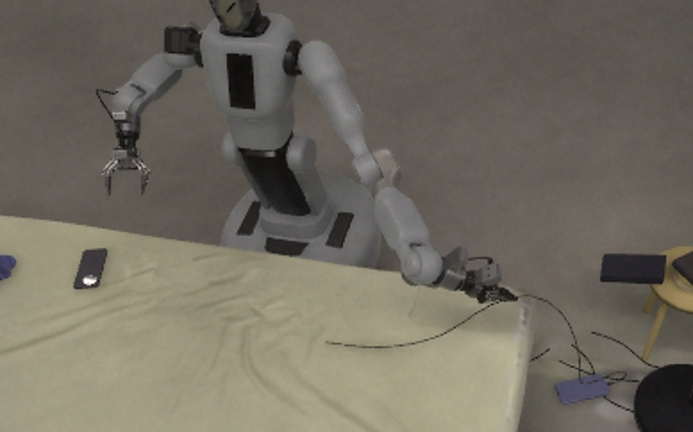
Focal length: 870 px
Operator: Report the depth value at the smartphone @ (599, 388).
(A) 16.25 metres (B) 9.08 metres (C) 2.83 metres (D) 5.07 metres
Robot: C
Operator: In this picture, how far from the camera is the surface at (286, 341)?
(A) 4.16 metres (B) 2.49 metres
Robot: B
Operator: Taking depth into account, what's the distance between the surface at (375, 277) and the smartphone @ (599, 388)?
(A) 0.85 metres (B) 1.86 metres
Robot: A
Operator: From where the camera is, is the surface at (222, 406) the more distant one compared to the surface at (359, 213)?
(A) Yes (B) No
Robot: B
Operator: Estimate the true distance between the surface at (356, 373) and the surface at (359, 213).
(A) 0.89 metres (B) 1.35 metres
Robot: A
